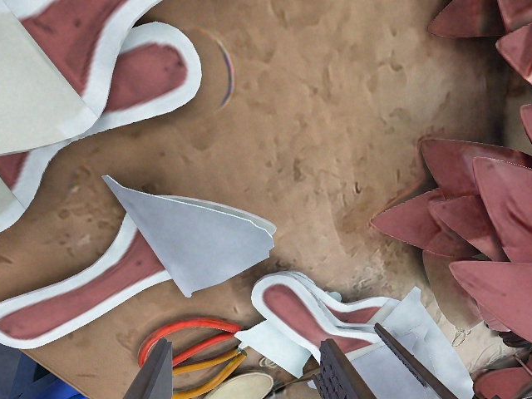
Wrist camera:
[request] Based on the hand-eye camera, up or down to aim at point 299,389?
[reply] down
[request] Does reaching the scissors seen at 207,322 mean moving the hand left or right?
[reply] left
[request] Question for the scene: gripper goes 3 inches ahead in its facing direction — is the scissors seen at 207,322 still beyond it?
[reply] yes
[request] How far are you from the insole seen at 37,319? Measure from the fingertips.
[reply] about 8 inches
[request] What's the forward offset of point 426,261 from the fingertips along the tool axis?
[reply] about 8 inches
[request] Ignoring left-right and up-down, how far ahead of the fingers along the tool axis is point 299,389?
[reply] about 10 inches
[request] Do we move right or left to line up with point 426,261?
[reply] right
[request] Which way is point 299,389 from the gripper, left or right?
[reply] right
